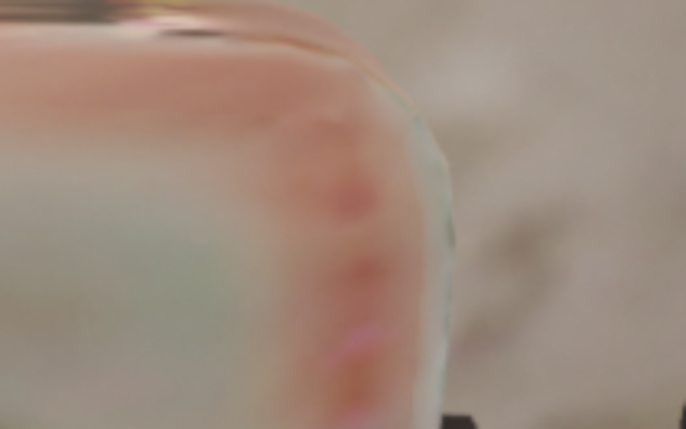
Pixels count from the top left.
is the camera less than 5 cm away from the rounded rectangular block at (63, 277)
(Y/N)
N
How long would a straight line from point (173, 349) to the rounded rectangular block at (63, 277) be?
approx. 0.9 cm
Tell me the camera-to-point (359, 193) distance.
approx. 11.5 cm
